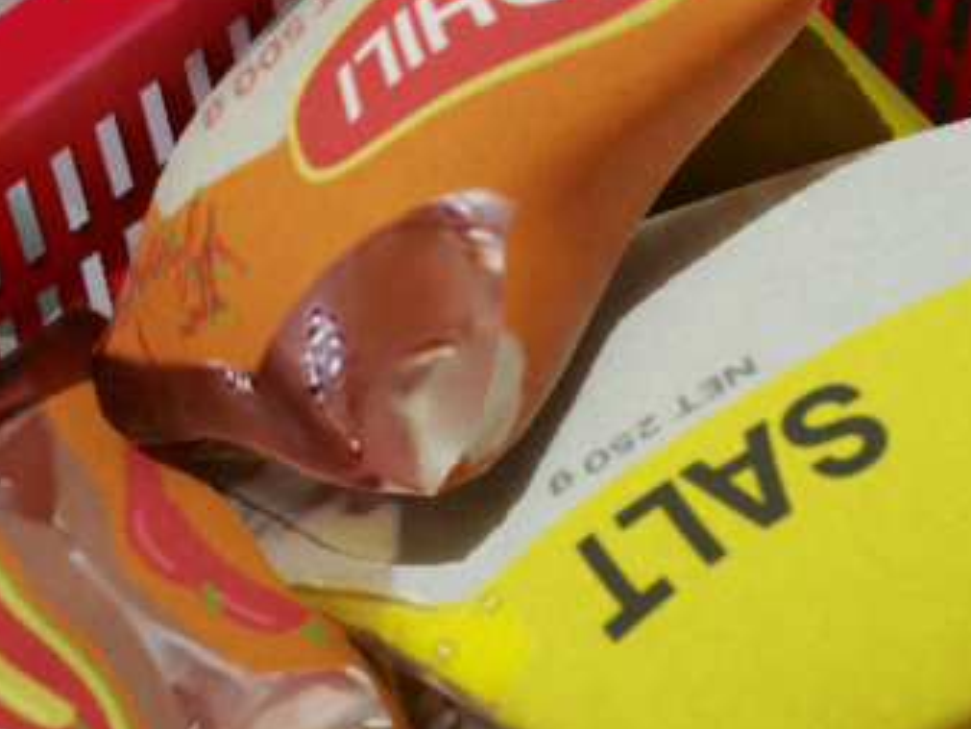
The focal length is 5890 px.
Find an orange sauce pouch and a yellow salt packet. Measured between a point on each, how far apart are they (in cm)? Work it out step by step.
Orange sauce pouch: pixel (448, 90), depth ≈ 83.4 cm
Yellow salt packet: pixel (828, 430), depth ≈ 81.9 cm
Gap across the image ≈ 7.1 cm
Depth gap = 83.4 − 81.9 = 1.5 cm
Straight-line distance = √(gap across the image² + depth gap²) = √(7.1² + 1.5²) = 7.3 cm
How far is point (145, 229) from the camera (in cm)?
86.1
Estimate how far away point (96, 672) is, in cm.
82.9
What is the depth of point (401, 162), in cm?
82.7
